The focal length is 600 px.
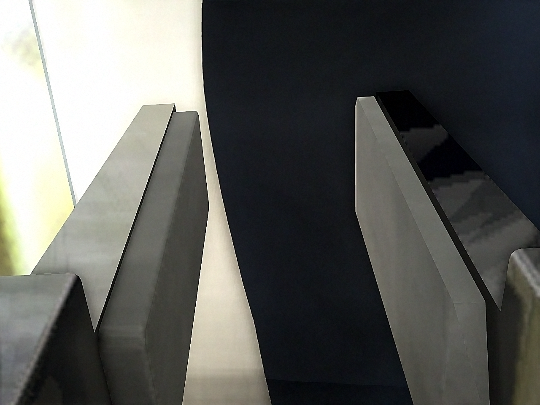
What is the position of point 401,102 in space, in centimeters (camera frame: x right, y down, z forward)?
(1.6, -1.2, 7.1)

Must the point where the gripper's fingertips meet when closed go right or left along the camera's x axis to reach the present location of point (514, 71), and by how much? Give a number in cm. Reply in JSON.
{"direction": "right", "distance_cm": 3.2}

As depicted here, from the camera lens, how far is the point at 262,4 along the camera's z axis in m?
0.084

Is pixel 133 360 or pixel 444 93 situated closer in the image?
pixel 133 360

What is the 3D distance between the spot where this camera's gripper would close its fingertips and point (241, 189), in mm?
26

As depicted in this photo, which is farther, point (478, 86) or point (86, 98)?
point (86, 98)

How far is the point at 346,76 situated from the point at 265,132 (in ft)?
0.055

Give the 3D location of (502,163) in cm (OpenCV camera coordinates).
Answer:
(3.4, -0.6, 8.7)

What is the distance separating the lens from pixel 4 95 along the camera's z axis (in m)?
0.111

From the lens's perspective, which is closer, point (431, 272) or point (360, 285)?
point (431, 272)

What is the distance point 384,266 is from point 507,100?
1.45 inches

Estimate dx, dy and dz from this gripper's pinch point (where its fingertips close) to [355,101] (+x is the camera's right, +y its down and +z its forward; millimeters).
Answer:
(12, -10, 15)

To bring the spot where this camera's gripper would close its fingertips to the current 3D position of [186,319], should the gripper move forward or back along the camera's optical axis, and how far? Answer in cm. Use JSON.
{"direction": "back", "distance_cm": 2.3}

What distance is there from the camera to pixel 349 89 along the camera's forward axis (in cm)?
9.2

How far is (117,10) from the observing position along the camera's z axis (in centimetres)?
11.0

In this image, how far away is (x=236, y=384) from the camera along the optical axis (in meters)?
0.124

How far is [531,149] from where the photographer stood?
8.4 centimetres

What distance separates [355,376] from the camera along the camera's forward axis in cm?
10.2

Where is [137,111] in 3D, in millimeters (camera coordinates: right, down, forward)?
(-25, -17, 113)

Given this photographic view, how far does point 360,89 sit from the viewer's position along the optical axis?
0.300 ft

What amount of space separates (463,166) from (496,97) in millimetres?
33

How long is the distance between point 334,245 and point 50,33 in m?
0.065

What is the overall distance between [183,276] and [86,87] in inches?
2.73

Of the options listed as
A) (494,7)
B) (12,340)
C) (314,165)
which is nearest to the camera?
(12,340)

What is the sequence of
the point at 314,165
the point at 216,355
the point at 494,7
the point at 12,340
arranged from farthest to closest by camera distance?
1. the point at 216,355
2. the point at 314,165
3. the point at 494,7
4. the point at 12,340

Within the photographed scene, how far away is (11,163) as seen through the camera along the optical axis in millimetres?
113
